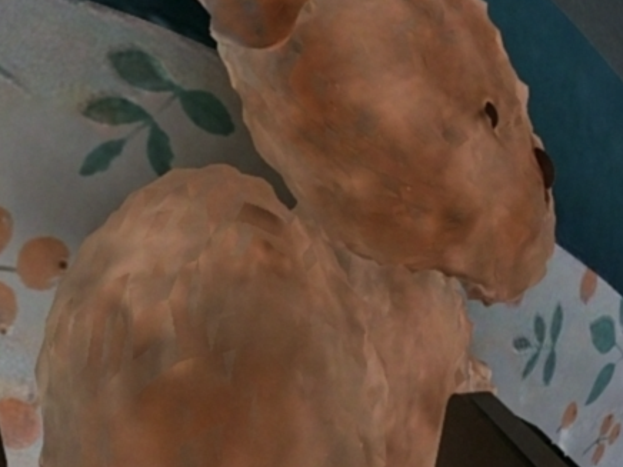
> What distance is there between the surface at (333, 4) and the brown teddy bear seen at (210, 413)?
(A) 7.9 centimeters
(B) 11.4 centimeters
B
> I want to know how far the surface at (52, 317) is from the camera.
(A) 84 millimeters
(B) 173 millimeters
A
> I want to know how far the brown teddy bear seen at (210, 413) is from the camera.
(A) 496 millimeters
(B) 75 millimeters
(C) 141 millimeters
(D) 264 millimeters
B
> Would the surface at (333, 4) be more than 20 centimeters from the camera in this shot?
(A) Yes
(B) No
B
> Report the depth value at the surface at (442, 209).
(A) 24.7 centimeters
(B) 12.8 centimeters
B
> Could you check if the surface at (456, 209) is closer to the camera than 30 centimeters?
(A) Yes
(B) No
A
